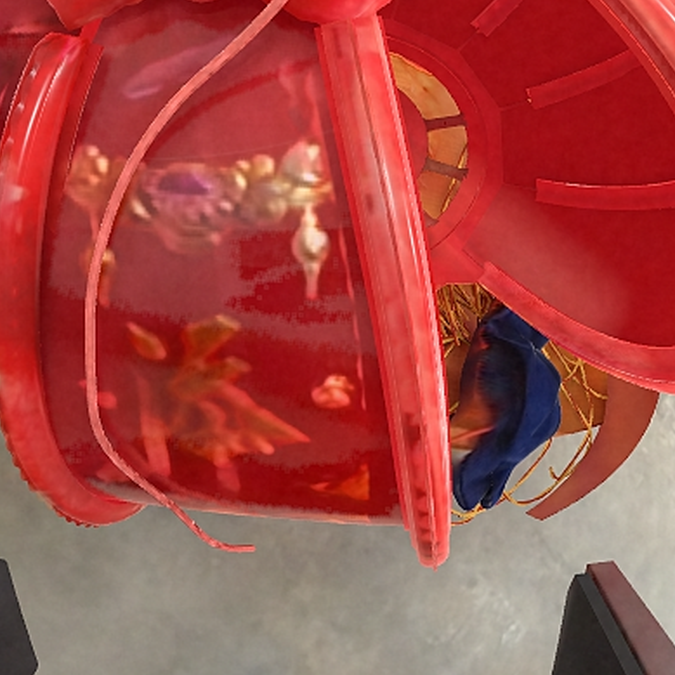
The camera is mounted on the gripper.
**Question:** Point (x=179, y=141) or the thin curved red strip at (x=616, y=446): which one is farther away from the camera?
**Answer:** The thin curved red strip at (x=616, y=446)

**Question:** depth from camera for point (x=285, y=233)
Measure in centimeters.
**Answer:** Approximately 17.2 centimeters

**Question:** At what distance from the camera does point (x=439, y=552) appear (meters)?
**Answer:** Approximately 0.228 meters

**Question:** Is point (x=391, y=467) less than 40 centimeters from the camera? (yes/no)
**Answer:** Yes

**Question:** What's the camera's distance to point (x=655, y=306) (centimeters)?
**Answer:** Approximately 37.1 centimeters

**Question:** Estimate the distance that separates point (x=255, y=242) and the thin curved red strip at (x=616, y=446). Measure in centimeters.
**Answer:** Approximately 56.5 centimeters

